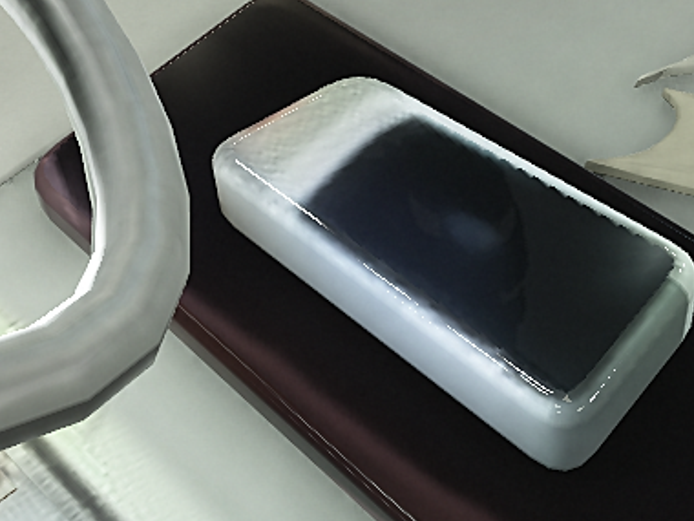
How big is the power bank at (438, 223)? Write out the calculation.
True size ≈ 8.1 cm
Edge pixels: (287, 106), (647, 385)
Size in pixels = √((647 − 287)² + (385 − 106)²) = 455 px
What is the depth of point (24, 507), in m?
0.243
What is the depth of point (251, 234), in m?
0.262
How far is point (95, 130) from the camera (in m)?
0.103
